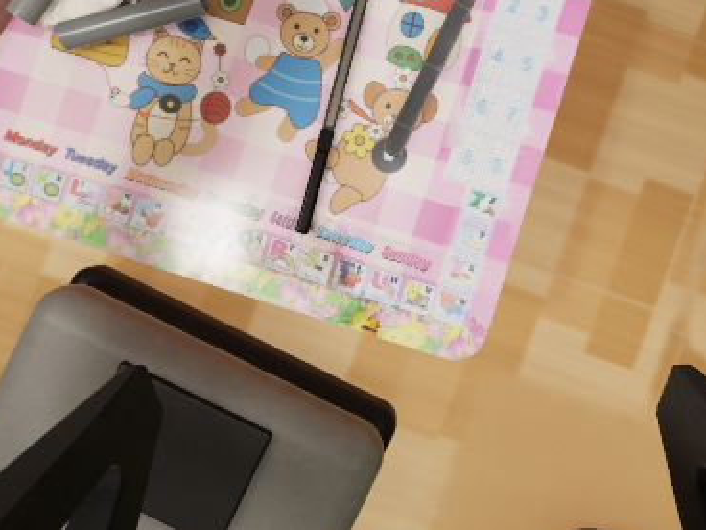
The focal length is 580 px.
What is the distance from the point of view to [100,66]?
584 millimetres

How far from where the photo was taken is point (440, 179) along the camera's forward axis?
22.22 inches

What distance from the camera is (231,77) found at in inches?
22.53

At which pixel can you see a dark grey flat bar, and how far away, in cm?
(396,148), 56.1 cm

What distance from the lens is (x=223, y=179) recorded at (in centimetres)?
58.7

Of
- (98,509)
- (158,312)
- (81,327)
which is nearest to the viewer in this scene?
(98,509)

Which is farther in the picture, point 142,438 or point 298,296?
point 298,296

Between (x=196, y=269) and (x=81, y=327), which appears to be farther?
(x=81, y=327)

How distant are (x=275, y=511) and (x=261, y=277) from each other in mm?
316

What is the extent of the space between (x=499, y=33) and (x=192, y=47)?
30.7 centimetres

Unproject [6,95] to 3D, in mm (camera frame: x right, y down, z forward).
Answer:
(-342, -175, 598)

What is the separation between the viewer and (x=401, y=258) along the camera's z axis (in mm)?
579

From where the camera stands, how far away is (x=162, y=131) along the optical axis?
0.587m

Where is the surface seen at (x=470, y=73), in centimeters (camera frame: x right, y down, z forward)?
(11.8, -19.2, 54.6)

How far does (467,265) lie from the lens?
57.3cm

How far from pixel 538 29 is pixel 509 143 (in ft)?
0.383

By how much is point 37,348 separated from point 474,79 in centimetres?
60.0

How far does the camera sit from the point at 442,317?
583 mm
